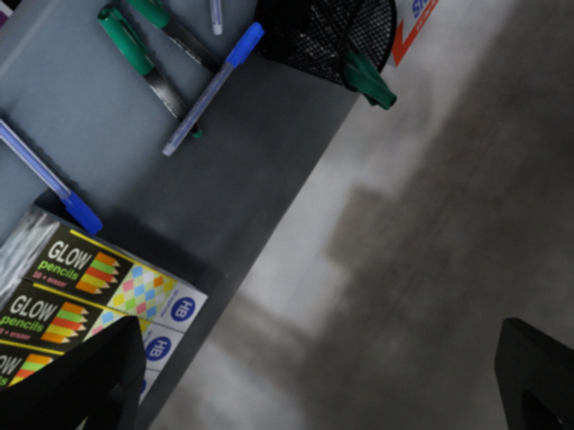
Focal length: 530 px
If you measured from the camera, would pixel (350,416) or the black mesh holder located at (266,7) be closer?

The black mesh holder located at (266,7)

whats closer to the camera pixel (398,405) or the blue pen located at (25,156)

The blue pen located at (25,156)

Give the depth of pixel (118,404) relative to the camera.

105 mm

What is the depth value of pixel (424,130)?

713 mm

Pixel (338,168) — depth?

739 mm

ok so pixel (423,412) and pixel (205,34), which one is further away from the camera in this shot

Pixel (423,412)

